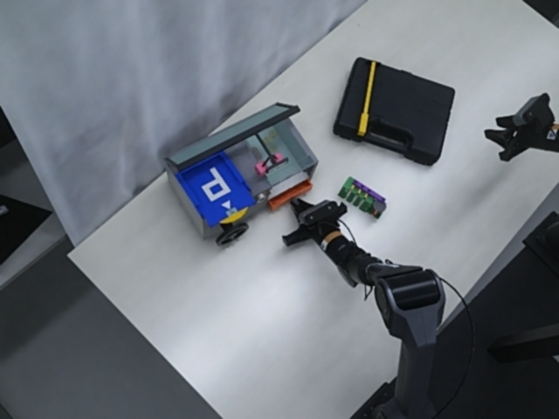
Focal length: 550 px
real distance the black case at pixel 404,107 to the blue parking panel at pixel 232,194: 1.7 ft.
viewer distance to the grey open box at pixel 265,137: 4.0 ft.
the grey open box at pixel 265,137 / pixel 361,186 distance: 0.8 ft.
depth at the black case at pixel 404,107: 4.4 ft.
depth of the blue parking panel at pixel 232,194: 3.7 ft.
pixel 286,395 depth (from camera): 3.8 ft.
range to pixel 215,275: 4.0 ft.
